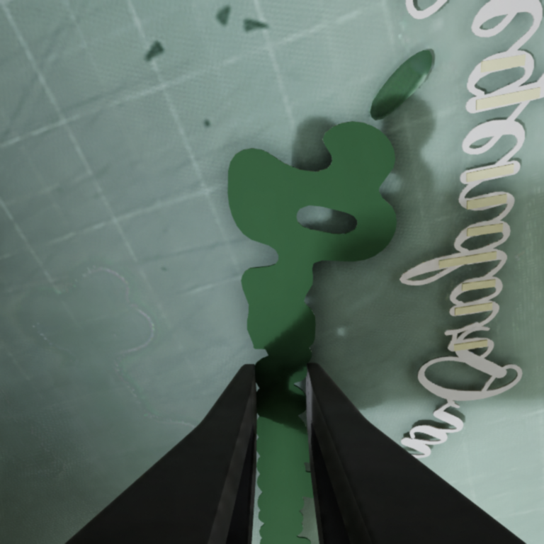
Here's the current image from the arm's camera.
- Give the range difference of the spot at pixel <457, 324> relative to the green lettering cutout near <360, 156>.
a. 4.2 cm
b. 2.0 cm
c. 0.5 cm
d. 1.0 cm
- a
- I want to know how far the small green scrap near <397, 89> is from the white script cutout near <522, 57>.
a. 2.6 cm
b. 1.2 cm
- a
- Estimate the distance between the camera and the white script cutout near <522, 57>.
a. 9.2 cm
b. 2.1 cm
c. 4.3 cm
- a
- From the camera's viewpoint, is the spot at pixel <279, 151> closer in than the spot at pixel <275, 523>?
a. Yes
b. No
- a
- Please report the distance between the lens and the spot at pixel <367, 219>.
a. 80.5 cm
b. 38.7 cm
c. 8.9 cm
d. 18.6 cm
- c
